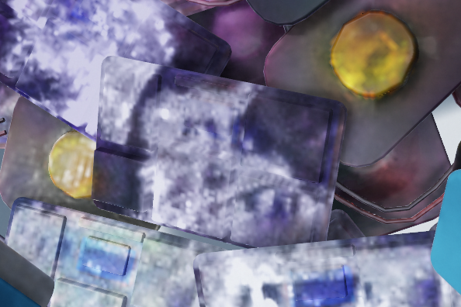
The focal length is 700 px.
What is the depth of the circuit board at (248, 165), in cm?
18.4
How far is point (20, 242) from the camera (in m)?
0.194
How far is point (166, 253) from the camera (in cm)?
18.4
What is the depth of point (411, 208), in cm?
17.5
